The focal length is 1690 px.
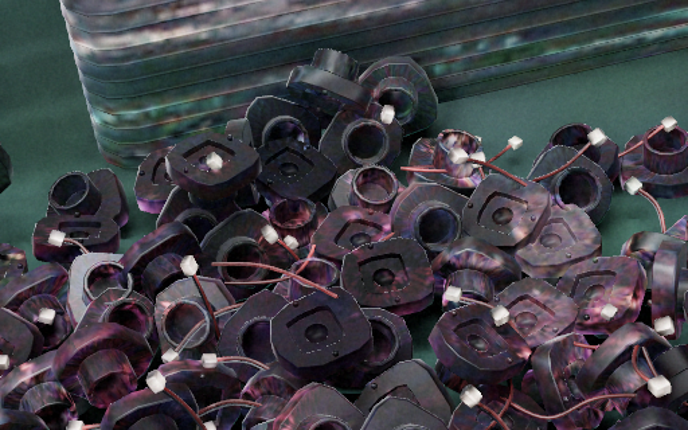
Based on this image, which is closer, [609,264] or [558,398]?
[558,398]

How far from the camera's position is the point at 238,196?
20.15 inches

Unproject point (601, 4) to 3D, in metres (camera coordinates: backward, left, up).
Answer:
(-0.549, -0.084, 0.068)

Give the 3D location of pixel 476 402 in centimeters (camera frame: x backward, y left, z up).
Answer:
(-42.4, -3.3, -4.7)

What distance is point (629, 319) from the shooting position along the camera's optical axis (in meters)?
0.462

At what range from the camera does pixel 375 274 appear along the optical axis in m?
0.481

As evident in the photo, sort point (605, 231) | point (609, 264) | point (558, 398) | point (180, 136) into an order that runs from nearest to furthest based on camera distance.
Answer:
point (558, 398)
point (609, 264)
point (605, 231)
point (180, 136)

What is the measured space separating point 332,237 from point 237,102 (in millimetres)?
69

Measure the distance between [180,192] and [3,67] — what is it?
0.413 feet

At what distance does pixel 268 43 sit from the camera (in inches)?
20.88

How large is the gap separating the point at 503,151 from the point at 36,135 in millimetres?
160

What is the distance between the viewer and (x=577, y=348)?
1.482ft

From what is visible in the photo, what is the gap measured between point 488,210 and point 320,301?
0.235 ft

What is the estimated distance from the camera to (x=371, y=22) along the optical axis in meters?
0.534

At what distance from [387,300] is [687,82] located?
149 millimetres

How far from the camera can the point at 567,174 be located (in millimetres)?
499

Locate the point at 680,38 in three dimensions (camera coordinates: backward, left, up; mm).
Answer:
(-565, -113, 59)

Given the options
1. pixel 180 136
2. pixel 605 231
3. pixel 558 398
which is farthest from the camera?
pixel 180 136

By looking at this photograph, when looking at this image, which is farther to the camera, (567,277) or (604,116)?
(604,116)

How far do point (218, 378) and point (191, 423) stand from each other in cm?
1.4

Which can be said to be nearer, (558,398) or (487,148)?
(558,398)

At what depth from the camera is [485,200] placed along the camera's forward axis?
498 mm

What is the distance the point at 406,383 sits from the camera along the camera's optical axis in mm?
449
